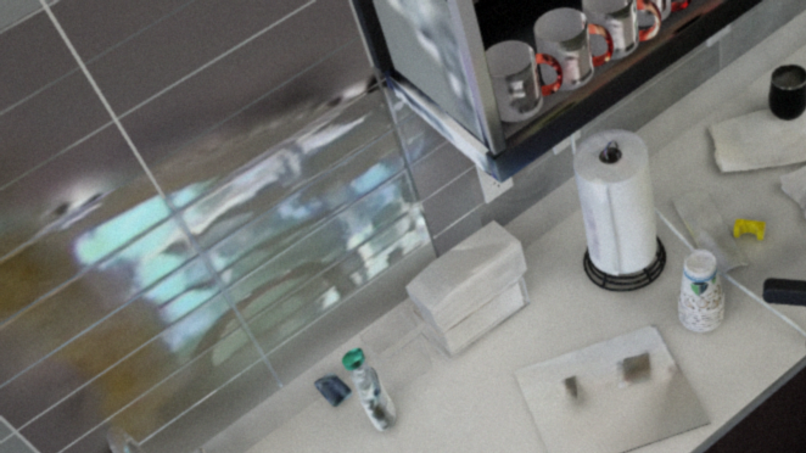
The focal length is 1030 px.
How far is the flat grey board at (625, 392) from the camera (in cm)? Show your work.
Physical size ≈ 30.1 cm
Opposite edges: (535, 423), (682, 373)
Size in the image = √((682 - 535)² + (423 - 373)²) = 155 px
Distance = focal length · physical size / size in the image = 1030 · 30.1 / 155 = 200.0 cm
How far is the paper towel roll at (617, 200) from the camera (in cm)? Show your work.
Physical size ≈ 13.9 cm
Opposite edges: (581, 206), (652, 196)
Size in the image = √((652 - 581)² + (206 - 196)²) = 72 px
Distance = focal length · physical size / size in the image = 1030 · 13.9 / 72 = 198.8 cm
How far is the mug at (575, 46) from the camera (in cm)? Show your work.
Physical size ≈ 11.6 cm
Opposite edges: (554, 9), (592, 75)
Size in the image = √((592 - 554)² + (75 - 9)²) = 76 px
Distance = focal length · physical size / size in the image = 1030 · 11.6 / 76 = 157.2 cm
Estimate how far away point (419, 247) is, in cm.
205.2
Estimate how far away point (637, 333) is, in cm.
206.7
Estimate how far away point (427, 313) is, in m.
2.026
